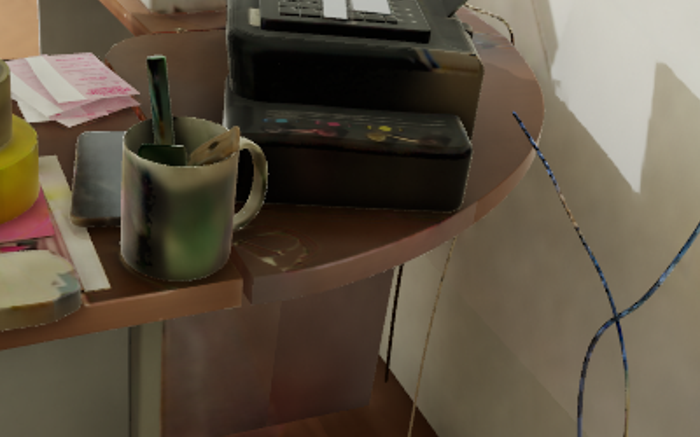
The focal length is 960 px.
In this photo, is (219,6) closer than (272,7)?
No

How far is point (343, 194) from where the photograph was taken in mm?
786

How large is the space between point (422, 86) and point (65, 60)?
1.324 ft

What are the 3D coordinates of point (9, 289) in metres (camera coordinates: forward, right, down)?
(0.614, -0.221, 0.046)

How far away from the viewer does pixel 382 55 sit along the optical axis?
79.7cm

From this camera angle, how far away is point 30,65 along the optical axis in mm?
958

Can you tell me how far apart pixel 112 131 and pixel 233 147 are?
25.6cm

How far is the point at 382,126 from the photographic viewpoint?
2.608ft

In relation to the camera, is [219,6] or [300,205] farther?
[219,6]

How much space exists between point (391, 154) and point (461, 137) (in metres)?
0.066

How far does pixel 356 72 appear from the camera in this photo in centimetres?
79.9

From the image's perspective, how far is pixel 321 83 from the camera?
2.634ft

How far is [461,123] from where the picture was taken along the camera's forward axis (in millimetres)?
824

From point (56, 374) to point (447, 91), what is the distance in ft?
1.293

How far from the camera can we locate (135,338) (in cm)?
73.7

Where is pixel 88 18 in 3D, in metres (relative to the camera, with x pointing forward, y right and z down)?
(2.023, -0.564, -0.433)
